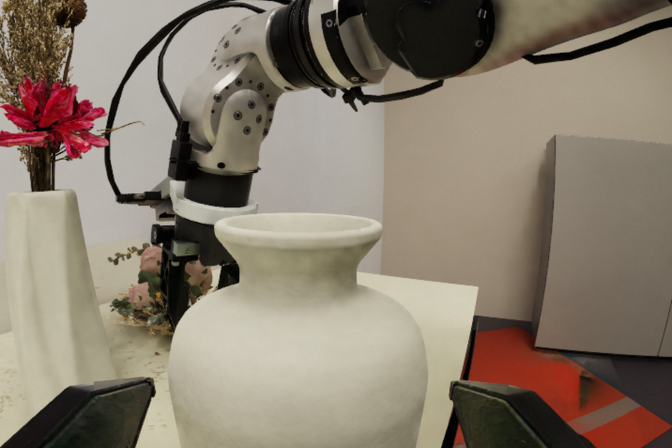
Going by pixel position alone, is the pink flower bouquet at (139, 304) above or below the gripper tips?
above

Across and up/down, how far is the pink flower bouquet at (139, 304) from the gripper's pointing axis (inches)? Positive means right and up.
(-6.2, -2.3)

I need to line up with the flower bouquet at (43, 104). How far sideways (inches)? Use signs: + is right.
-5.7

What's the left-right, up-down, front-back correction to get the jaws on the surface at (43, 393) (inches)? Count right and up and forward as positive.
(-6.0, -2.5, 2.5)

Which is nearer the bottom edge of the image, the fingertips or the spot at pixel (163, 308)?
the fingertips

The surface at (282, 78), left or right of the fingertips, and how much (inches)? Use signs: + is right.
-0.6

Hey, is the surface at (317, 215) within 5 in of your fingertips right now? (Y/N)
Y

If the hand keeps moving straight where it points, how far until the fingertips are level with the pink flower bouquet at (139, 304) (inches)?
8.7

